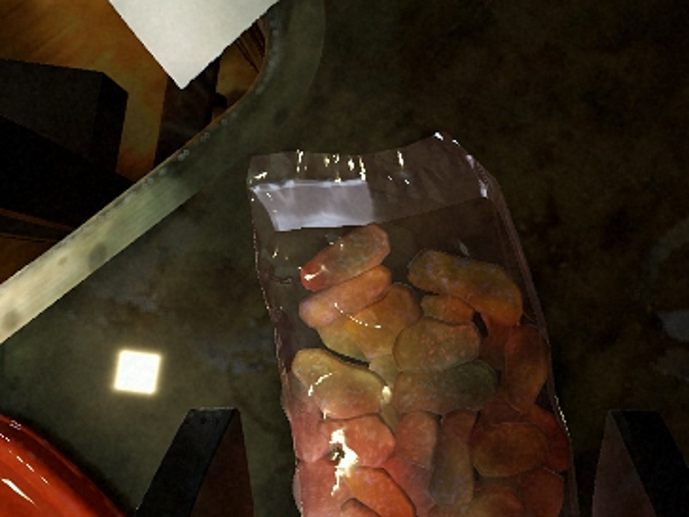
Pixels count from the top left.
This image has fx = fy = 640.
The range from the camera to the spot at pixel (519, 106) is one hundred ninety-eight millimetres.
From where the picture was taken, the spot at pixel (36, 148) is about six hundred twenty-two millimetres away.
The 3D distance between the spot at pixel (493, 127) and the spot at pixel (353, 95) comes to forty-five millimetres.
